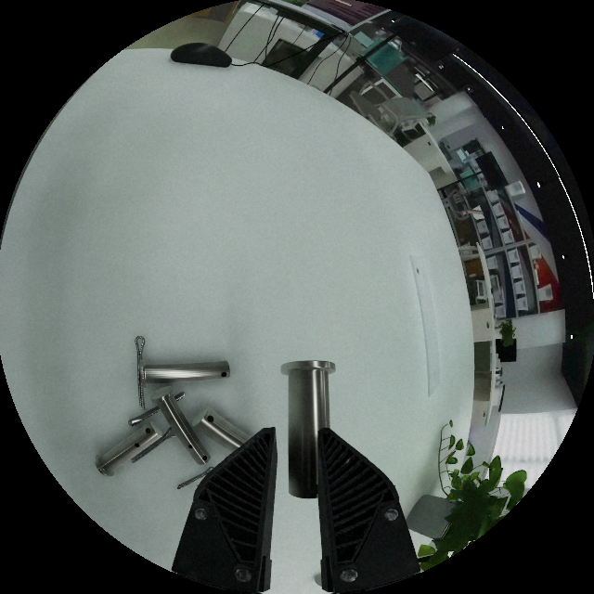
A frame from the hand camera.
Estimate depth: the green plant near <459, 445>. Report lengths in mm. 329 millimetres
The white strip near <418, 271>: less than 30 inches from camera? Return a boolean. True
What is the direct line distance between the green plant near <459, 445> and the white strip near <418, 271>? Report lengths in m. 0.483 metres
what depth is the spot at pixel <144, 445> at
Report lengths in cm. 8.9 centimetres
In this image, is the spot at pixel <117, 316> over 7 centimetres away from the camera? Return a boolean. True
